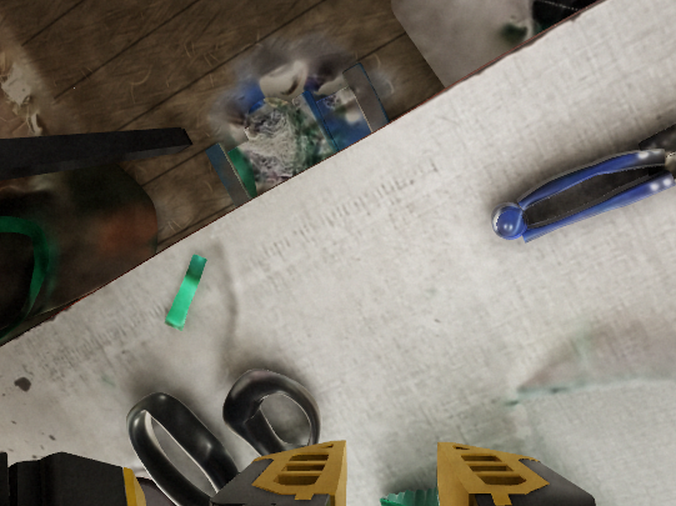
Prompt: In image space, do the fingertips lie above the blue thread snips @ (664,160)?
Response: no

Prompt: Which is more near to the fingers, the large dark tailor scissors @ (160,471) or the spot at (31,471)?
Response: the spot at (31,471)

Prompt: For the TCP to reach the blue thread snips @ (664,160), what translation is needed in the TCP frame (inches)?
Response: right: 4.4 inches, then up: 4.1 inches, then forward: 1.6 inches

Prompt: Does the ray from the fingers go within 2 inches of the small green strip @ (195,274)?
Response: no

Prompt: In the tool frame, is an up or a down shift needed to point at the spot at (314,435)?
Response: down

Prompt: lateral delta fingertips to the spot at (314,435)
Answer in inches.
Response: left: 1.5 inches

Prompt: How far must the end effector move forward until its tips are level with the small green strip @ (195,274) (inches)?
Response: 3.7 inches

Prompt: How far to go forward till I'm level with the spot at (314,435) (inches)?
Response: 3.3 inches

